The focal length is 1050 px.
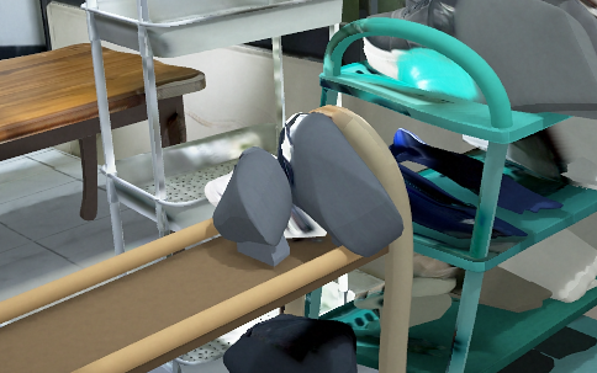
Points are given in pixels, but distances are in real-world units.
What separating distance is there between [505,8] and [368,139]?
220 mm

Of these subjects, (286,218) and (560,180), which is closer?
(286,218)

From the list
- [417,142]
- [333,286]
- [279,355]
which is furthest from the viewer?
[333,286]

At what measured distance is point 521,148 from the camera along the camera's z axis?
4.886 ft

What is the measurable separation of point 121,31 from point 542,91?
2.374 feet

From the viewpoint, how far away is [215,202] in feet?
4.171

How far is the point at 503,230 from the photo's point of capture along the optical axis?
1261 millimetres

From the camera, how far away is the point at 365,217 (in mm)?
1145

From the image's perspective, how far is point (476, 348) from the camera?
1.372 meters

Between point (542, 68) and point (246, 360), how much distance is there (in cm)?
51.6

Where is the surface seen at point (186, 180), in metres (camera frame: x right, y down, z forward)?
(-0.201, -0.011, 1.882)

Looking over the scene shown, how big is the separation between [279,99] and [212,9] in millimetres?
211

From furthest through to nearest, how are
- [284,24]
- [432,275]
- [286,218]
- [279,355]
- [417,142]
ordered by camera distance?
1. [284,24]
2. [432,275]
3. [417,142]
4. [279,355]
5. [286,218]

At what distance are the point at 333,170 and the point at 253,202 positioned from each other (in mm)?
97

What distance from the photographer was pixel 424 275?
60.58 inches

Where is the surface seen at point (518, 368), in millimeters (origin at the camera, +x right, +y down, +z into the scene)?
(334, 277, 1586)

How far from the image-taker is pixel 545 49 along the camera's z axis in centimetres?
117.2

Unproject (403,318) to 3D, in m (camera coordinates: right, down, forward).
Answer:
(0.126, 0.158, 1.249)

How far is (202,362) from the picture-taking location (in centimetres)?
172.7

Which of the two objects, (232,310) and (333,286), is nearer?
(232,310)

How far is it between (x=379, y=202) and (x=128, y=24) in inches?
24.70

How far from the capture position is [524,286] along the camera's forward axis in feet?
4.840

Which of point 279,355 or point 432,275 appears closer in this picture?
point 279,355
